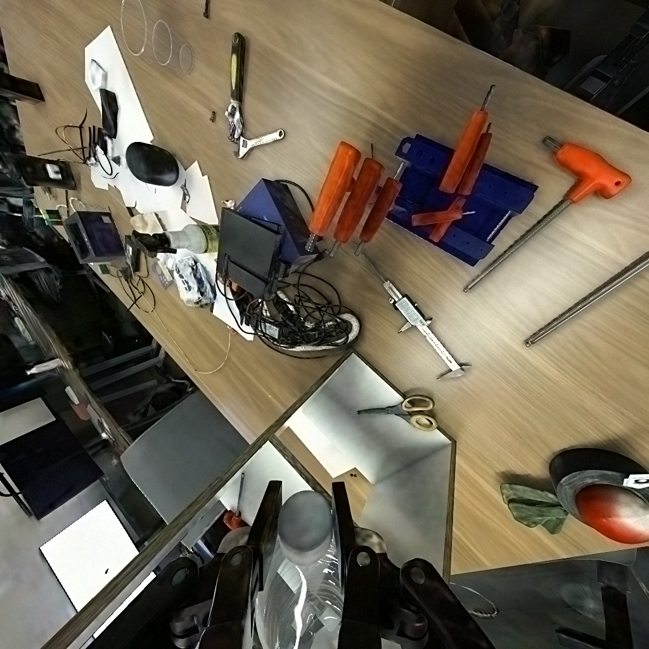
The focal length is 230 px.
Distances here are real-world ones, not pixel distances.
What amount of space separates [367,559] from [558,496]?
550 mm

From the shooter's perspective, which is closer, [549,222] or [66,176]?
[549,222]

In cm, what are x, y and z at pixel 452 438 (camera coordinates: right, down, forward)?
(28.4, 25.5, 52.3)

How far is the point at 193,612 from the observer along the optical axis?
0.262 feet

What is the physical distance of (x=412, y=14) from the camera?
64.3 cm

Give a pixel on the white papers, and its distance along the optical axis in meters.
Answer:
(101, 45), 0.686 meters

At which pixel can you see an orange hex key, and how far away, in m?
(596, 173), 0.297 m

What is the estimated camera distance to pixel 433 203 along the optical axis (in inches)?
16.08

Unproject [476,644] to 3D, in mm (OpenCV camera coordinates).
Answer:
(43, 90, 66)

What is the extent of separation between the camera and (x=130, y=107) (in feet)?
2.318

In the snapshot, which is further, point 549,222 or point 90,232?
point 90,232

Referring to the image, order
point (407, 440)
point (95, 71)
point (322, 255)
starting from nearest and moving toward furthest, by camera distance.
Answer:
point (322, 255) < point (407, 440) < point (95, 71)

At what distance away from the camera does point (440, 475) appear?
18.24 inches

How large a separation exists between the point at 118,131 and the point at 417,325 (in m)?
1.114

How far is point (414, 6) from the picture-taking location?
2.063ft

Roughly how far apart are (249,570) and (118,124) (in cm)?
118.6

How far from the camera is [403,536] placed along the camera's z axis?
42.2 centimetres

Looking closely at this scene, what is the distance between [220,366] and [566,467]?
0.954 m

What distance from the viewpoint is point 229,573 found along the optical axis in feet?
0.276

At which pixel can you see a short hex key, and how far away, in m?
(452,213), 0.289 m
